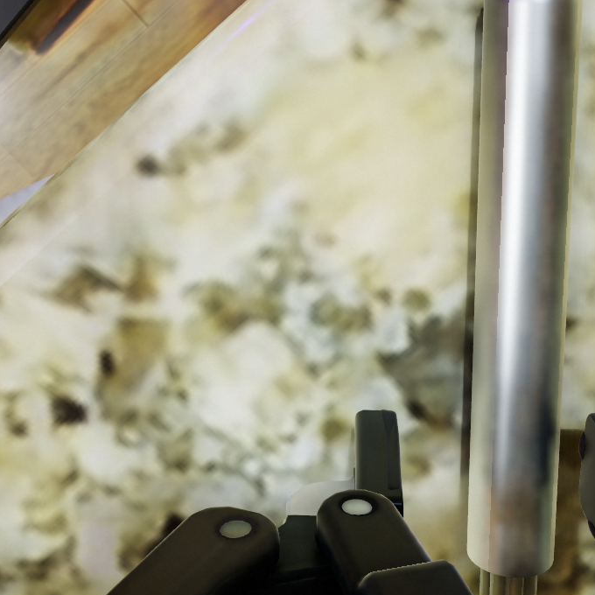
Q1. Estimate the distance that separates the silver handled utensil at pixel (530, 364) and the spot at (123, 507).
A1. 0.09 metres

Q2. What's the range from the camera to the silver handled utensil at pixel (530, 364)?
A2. 0.16 metres

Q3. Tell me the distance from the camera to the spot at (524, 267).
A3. 0.15 metres

